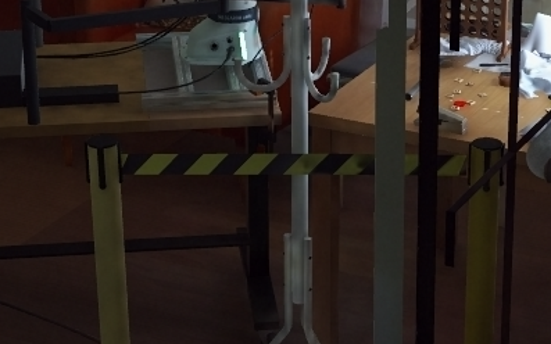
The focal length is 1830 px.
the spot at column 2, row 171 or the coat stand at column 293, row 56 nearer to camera The coat stand at column 293, row 56
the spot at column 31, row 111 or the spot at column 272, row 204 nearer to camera The spot at column 31, row 111
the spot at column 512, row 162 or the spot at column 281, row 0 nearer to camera The spot at column 512, row 162
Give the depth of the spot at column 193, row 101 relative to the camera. Around 472 cm
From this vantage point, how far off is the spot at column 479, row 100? Around 472 cm
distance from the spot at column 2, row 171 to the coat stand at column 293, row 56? Around 219 cm
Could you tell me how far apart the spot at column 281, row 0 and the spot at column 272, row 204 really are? Around 153 cm
